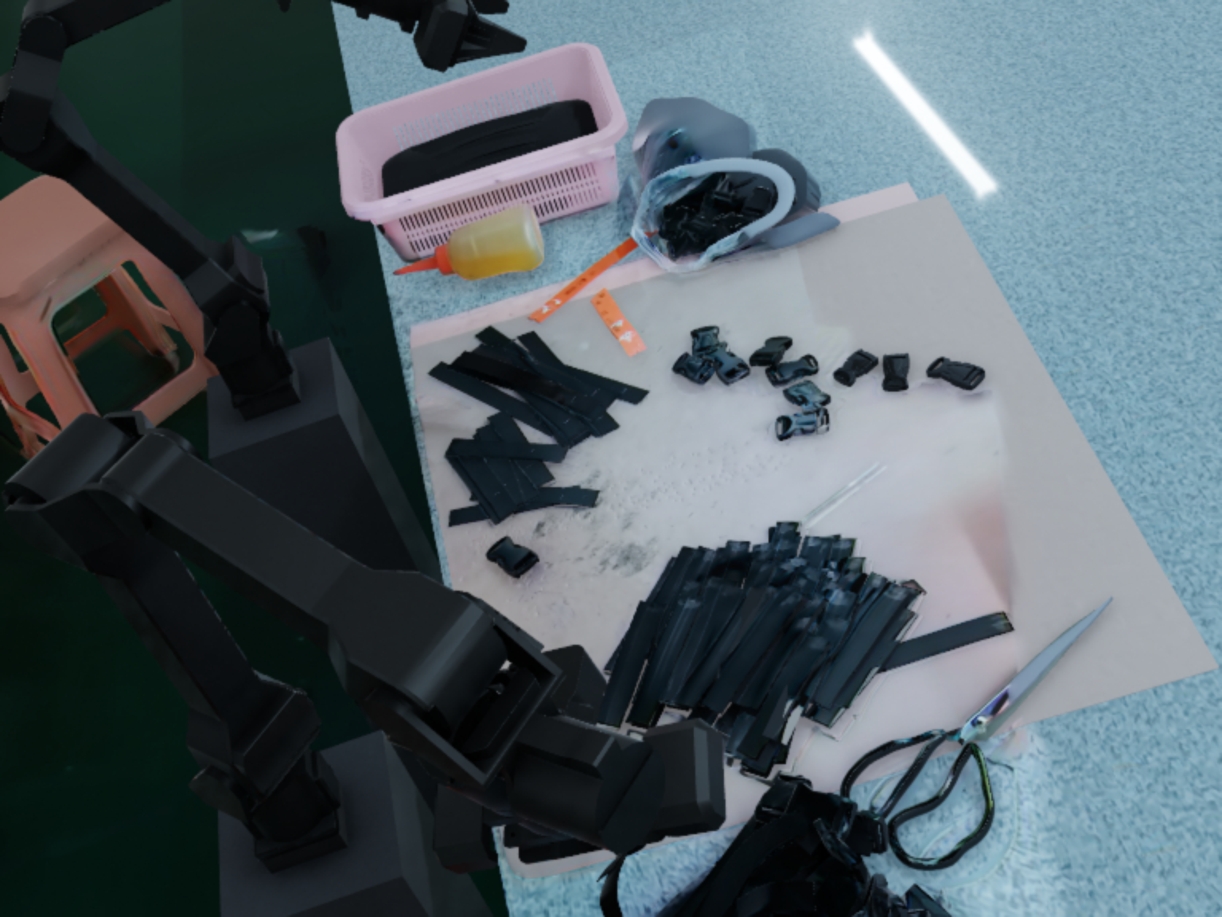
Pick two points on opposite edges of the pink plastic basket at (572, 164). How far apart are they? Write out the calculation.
Actual span ≈ 32.1 cm
Edge pixels: (342, 203), (625, 112)
Apparent span = √((625 - 342)² + (203 - 112)²) = 297 px
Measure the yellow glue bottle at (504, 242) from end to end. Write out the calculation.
Actual span ≈ 10.4 cm
Edge pixels: (448, 262), (540, 231)
Apparent span = √((540 - 448)² + (262 - 231)²) = 97 px
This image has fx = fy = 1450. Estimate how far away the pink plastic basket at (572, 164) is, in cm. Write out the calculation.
Distance = focal length · actual span / apparent span = 1450 · 32.1 / 297 = 156.7 cm
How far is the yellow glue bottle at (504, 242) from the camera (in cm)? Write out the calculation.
Distance = focal length · actual span / apparent span = 1450 · 10.4 / 97 = 155.5 cm
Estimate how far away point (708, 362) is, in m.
1.38
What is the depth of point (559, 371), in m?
1.43
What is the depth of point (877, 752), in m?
1.02
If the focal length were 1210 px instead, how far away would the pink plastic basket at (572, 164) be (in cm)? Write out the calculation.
Distance = focal length · actual span / apparent span = 1210 · 32.1 / 297 = 130.8 cm
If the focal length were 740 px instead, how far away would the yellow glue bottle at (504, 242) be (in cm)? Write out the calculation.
Distance = focal length · actual span / apparent span = 740 · 10.4 / 97 = 79.3 cm
